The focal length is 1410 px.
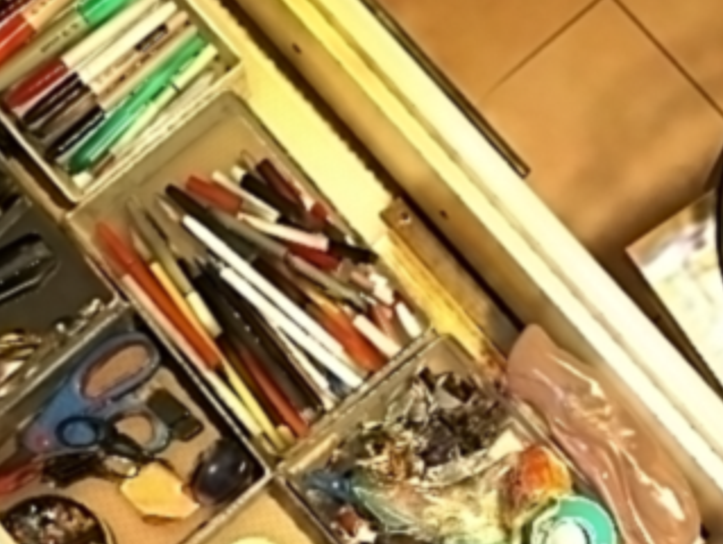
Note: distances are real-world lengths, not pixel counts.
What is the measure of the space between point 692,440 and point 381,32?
31.8cm

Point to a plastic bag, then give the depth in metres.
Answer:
(642, 499), 0.896 metres

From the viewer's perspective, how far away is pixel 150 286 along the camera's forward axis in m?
0.982

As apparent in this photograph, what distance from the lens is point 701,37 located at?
1811 millimetres

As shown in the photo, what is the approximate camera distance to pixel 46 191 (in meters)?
1.046

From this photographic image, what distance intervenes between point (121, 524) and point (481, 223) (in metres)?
0.336

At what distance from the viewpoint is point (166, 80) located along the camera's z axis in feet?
3.353

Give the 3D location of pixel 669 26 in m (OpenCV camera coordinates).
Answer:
(0.395, -0.313, 1.816)

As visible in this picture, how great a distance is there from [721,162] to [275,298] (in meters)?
0.328

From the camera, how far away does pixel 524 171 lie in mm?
962

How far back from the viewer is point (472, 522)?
0.924 m

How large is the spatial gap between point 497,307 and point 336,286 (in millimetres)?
118

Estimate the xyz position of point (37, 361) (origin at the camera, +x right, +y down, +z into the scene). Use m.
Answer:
(-0.223, 0.062, 0.978)

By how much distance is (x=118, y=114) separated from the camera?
1010 millimetres

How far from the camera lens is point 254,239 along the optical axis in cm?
98.3
